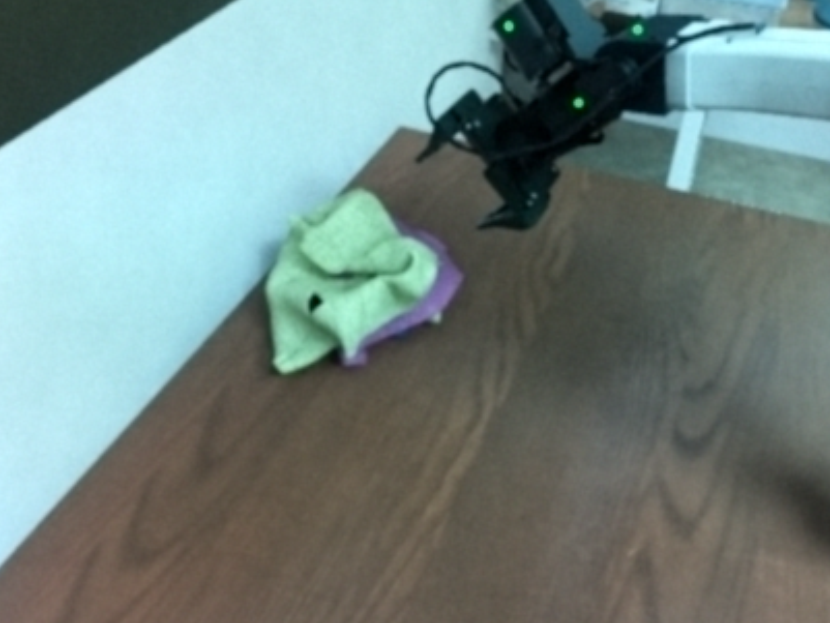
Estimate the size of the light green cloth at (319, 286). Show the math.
True span: about 17.8 cm
Endpoints: (271, 324), (395, 228)
Apparent span = sqrt((395 - 271)^2 + (324 - 228)^2) = 157 px
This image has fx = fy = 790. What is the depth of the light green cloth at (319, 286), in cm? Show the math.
Depth = focal length * true span / apparent span = 790 * 17.8 / 157 = 89.6 cm
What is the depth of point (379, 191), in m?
1.167
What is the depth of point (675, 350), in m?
0.935
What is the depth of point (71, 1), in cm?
62.8
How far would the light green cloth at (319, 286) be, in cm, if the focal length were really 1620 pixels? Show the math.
Depth = focal length * true span / apparent span = 1620 * 17.8 / 157 = 183.7 cm
